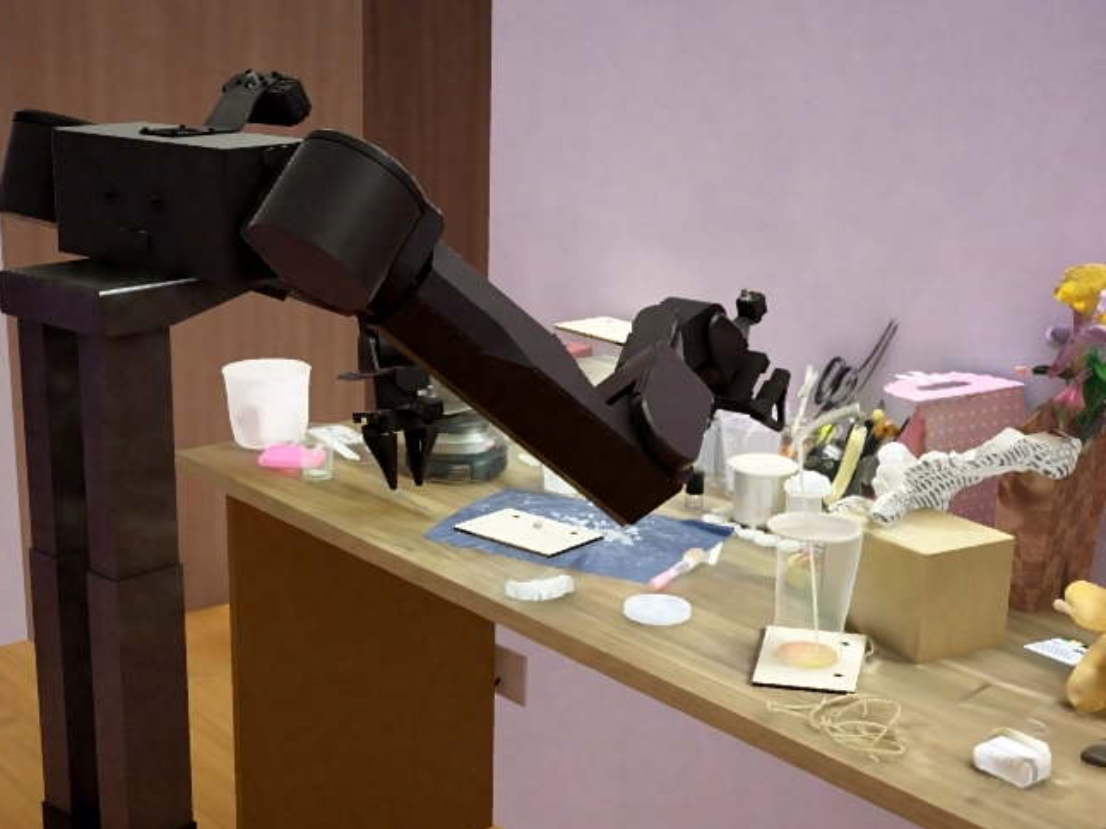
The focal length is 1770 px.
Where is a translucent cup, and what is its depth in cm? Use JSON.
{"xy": [817, 605], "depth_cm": 168.4}
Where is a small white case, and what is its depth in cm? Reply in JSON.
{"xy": [1028, 752], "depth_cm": 149.4}
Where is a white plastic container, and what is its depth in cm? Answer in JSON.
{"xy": [276, 394], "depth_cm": 243.7}
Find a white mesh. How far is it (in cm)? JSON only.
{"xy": [928, 473], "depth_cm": 178.6}
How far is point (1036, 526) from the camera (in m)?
1.829
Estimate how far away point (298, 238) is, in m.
1.447
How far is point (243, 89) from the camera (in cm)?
166.8
